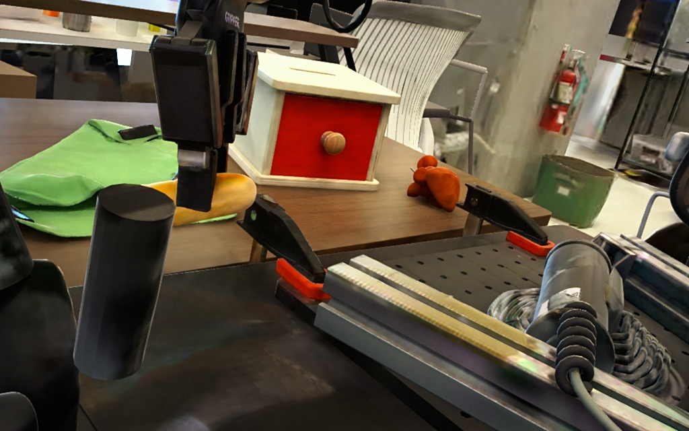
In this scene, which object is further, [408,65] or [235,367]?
[408,65]

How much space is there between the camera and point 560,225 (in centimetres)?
76.8

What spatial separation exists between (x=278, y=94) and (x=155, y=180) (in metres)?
0.146

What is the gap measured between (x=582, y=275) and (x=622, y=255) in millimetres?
133

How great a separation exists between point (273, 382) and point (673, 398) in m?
0.256

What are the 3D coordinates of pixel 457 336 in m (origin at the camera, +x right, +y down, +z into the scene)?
(0.059, 0.063, 0.353)

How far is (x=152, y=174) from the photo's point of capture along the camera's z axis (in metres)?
0.640

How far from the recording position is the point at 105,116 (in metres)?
0.806

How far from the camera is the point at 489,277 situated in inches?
21.42

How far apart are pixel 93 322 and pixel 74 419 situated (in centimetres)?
4.9

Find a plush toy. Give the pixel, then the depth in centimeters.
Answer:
[443, 187], 74.0 centimeters

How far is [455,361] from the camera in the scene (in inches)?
13.99

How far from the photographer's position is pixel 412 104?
171.1 centimetres

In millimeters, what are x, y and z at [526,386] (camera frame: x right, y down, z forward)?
(90, 85, 335)

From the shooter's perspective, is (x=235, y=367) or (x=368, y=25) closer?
(x=235, y=367)

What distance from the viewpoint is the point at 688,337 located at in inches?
19.93

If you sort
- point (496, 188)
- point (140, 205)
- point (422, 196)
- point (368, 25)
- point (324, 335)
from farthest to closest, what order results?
point (368, 25) > point (496, 188) > point (422, 196) > point (324, 335) > point (140, 205)

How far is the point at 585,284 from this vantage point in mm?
436

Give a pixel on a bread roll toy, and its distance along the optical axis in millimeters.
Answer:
(237, 200), 402 millimeters
